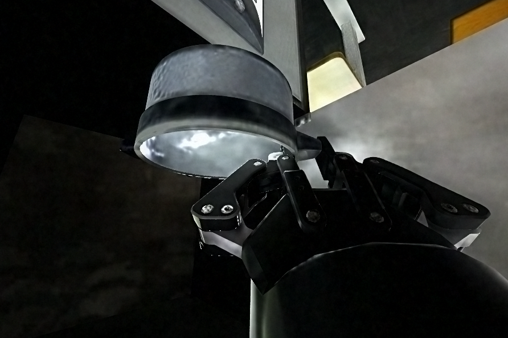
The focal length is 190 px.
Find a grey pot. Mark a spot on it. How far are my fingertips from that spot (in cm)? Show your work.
Where the fingertips would meet: pixel (301, 146), depth: about 17.2 cm
Grey pot: pixel (185, 111), depth: about 10.2 cm
Forward = object depth - fingertip depth = 10.2 - 17.2 = -7.0 cm
Right of the fingertips: about -7.7 cm
Down from the fingertips: about -1.2 cm
Straight-line distance = sqrt(forward^2 + right^2 + down^2) = sqrt((-7.0)^2 + (-7.7)^2 + (-1.2)^2) = 10.5 cm
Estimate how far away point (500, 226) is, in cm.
11.8
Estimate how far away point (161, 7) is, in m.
0.142
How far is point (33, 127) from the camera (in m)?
0.268
